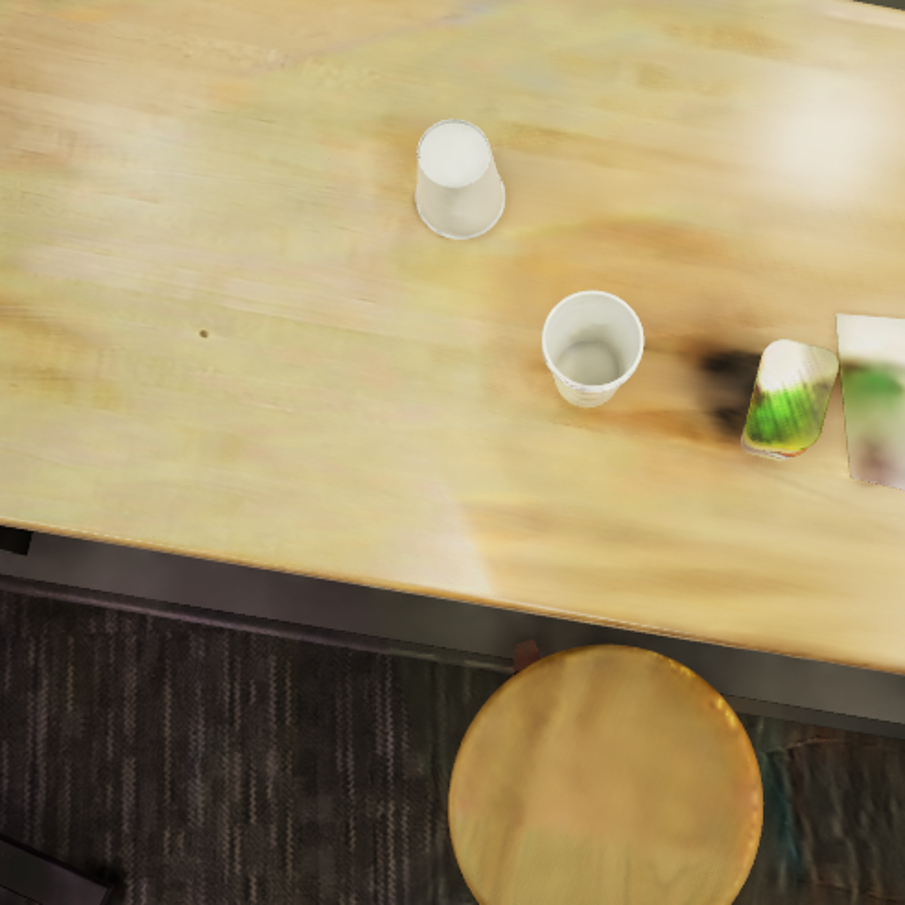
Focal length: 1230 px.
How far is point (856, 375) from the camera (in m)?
1.054
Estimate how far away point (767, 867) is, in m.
1.904
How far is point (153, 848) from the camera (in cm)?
185.3
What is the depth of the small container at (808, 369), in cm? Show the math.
True size ≈ 9.0 cm
Opposite edges: (777, 453), (805, 343)
Apparent size = √((805 − 777)² + (453 − 343)²) = 114 px
Distance from the camera = focal length × true size ÷ apparent size = 1230 × 9.0 ÷ 114 = 97.1 cm
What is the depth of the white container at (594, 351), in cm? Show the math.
True size ≈ 8.0 cm
Opposite edges: (555, 379), (628, 306)
Apparent size = √((628 − 555)² + (379 − 306)²) = 103 px
Distance from the camera = focal length × true size ÷ apparent size = 1230 × 8.0 ÷ 103 = 95.5 cm
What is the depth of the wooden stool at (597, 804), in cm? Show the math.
True size ≈ 32.6 cm
Opposite edges: (451, 775), (759, 837)
Apparent size = √((759 − 451)² + (837 − 775)²) = 314 px
Distance from the camera = focal length × true size ÷ apparent size = 1230 × 32.6 ÷ 314 = 127.7 cm
